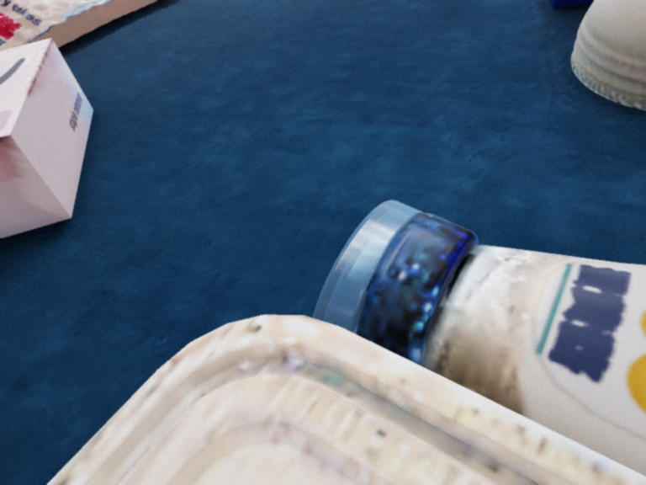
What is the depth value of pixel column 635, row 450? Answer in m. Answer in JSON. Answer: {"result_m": 0.105}
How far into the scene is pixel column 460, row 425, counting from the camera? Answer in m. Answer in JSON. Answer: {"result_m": 0.086}
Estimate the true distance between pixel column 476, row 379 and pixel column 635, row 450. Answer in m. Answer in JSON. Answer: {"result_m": 0.036}
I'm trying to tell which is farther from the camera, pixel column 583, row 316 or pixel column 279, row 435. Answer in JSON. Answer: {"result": "pixel column 583, row 316"}
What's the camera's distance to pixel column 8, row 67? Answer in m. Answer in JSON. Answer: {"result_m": 0.296}
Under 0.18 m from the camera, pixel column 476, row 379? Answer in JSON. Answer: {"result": true}
